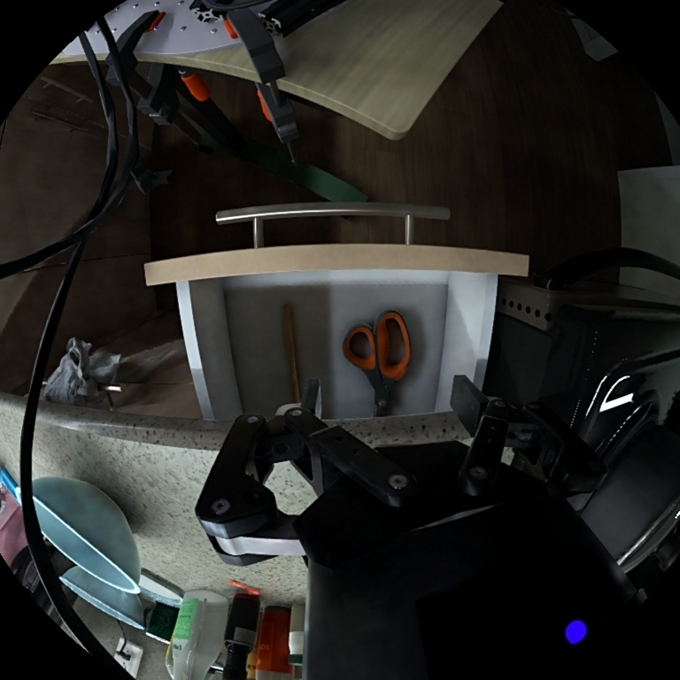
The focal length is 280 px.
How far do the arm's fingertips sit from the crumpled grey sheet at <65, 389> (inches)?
about 15.2 inches
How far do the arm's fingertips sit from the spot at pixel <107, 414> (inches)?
about 10.1 inches
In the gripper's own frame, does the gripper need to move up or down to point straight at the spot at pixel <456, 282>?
up
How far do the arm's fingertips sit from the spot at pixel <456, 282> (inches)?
about 6.2 inches
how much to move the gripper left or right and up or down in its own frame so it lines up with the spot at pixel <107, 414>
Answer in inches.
left: 9.9 inches, down: 1.9 inches
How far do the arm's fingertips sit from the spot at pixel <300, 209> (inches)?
about 6.1 inches
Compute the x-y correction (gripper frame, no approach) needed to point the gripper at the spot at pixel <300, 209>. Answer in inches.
left: 2.4 inches, up: 4.7 inches
